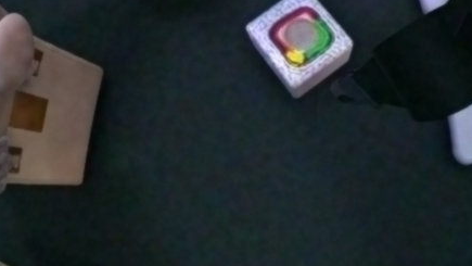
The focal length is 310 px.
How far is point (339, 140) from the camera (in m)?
0.143
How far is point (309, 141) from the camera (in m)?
0.147
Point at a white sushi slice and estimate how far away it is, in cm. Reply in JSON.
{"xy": [313, 41], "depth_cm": 13.4}
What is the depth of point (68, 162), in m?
0.155
